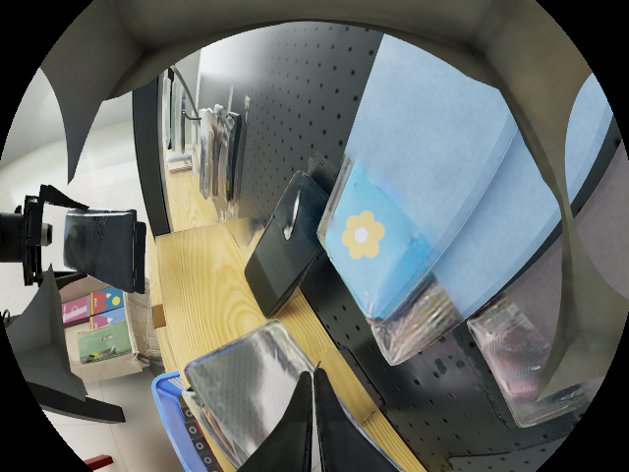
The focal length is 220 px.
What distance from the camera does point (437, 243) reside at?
2.81 inches

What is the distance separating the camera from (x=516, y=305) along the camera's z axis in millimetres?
72

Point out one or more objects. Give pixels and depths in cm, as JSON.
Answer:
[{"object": "black rectangular slab", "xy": [289, 229], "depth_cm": 21.2}, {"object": "dark cases", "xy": [113, 248], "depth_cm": 16.0}]

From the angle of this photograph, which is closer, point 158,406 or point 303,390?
point 303,390

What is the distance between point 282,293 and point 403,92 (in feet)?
0.658

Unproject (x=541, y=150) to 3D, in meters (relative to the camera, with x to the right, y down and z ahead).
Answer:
(0.015, -0.006, 0.009)

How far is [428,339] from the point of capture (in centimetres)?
8.2

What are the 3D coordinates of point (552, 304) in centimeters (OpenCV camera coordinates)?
(10.8, 3.1, 5.5)

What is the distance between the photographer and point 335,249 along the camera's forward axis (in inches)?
5.75

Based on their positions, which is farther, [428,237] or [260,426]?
[260,426]

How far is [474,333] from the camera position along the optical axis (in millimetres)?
93

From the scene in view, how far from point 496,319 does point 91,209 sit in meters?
0.395

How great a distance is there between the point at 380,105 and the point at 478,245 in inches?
3.35

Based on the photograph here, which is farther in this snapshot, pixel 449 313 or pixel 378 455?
pixel 449 313

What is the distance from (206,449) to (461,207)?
1.562 ft

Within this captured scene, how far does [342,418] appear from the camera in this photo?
0.164 feet

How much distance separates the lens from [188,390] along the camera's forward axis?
15.1cm

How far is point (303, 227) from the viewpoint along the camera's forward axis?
0.198 metres
